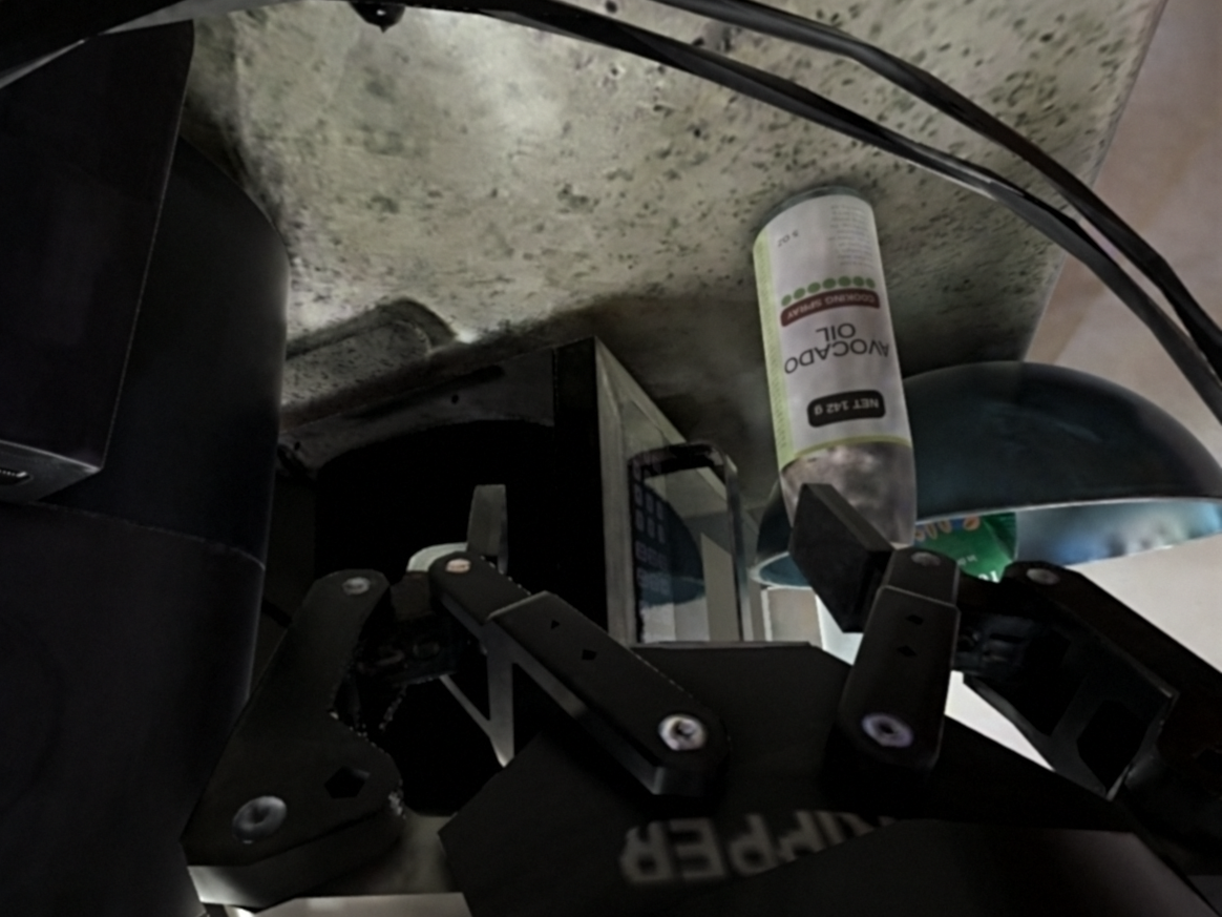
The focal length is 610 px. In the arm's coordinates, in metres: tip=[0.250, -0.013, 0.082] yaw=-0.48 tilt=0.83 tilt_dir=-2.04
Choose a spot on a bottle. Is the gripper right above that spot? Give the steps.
Bottle: at (805, 257)
Going straight down, the gripper lands at: (613, 42)
Gap right in the picture ≈ 0.088 m
Gap up in the picture ≈ -0.063 m
Picture right, in the arm's axes = (cos(yaw), sin(yaw)) = (cos(-0.48), sin(-0.48)) = (0.887, -0.462)
Picture up, in the arm's axes = (-sin(yaw), cos(yaw)) = (0.462, 0.887)
Move = gap right · picture right + gap up · picture up = 0.088 · (0.887, -0.462) + (-0.063) · (0.462, 0.887) = (0.049, -0.097) m
Goal = tip + move = (0.250, -0.013) + (0.049, -0.097) = (0.299, -0.110) m
Length of the move = √(0.049² + (-0.097)²) = 0.109 m
Lined up (within 0.02 m)? 0.109 ≥ 0.02, so no
